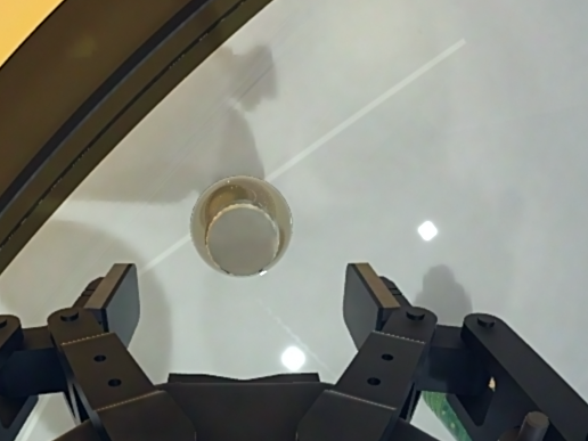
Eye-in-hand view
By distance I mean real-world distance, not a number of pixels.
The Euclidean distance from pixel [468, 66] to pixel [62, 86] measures 15 inches.
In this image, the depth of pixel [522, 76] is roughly 16 inches.
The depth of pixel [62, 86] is 14 inches.
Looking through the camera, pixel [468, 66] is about 15 inches away.
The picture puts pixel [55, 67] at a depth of 13 inches.
